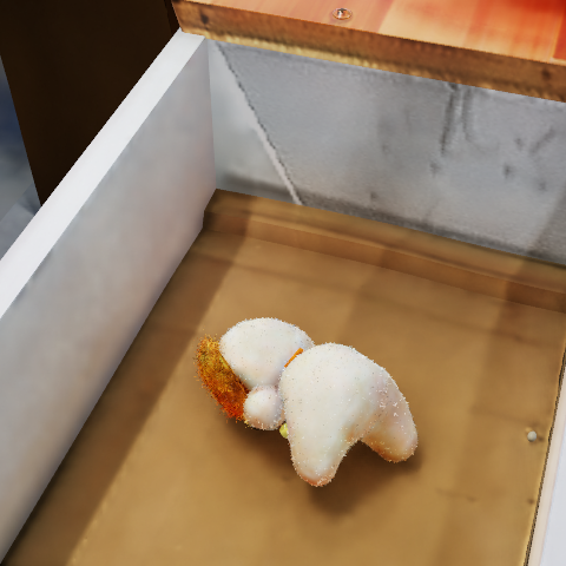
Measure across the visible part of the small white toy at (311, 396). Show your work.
True size: about 6.6 cm
Edges: (230, 329), (389, 460)
Size in the image = sqrt((389 - 230)^2 + (460 - 329)^2) = 206 px
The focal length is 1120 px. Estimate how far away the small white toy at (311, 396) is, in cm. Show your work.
Depth = focal length * true size / size in the image = 1120 * 6.6 / 206 = 35.9 cm
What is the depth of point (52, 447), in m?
0.346
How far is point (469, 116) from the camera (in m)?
0.393
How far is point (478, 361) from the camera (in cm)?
40.2
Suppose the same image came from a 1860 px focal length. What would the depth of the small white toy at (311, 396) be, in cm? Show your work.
Depth = focal length * true size / size in the image = 1860 * 6.6 / 206 = 59.6 cm
